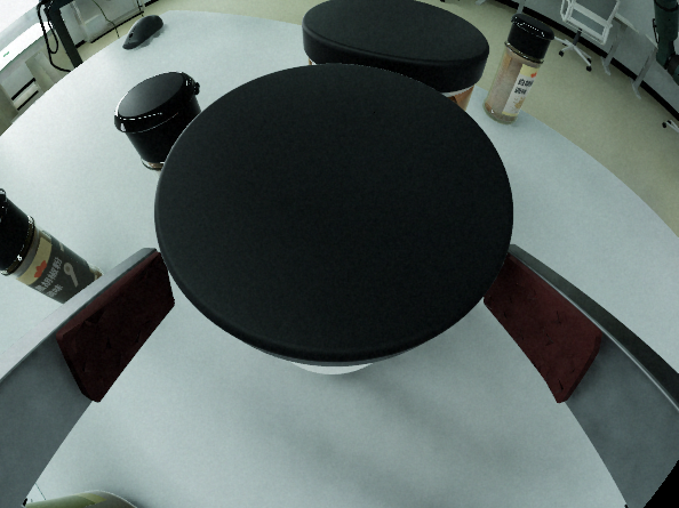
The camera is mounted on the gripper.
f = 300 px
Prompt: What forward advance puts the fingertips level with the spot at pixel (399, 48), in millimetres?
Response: ~41 mm.

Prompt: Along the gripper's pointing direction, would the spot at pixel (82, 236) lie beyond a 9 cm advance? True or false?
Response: True.

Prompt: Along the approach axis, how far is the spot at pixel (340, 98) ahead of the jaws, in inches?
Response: ~0.6 in.

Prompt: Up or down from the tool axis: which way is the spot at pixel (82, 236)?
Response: Down.

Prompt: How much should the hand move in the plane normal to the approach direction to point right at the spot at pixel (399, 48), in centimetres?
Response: Right by 2.5 cm / up by 6.8 cm.

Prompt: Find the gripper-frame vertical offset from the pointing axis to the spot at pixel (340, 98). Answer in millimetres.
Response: Up by 45 mm.

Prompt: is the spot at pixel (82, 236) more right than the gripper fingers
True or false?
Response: False.

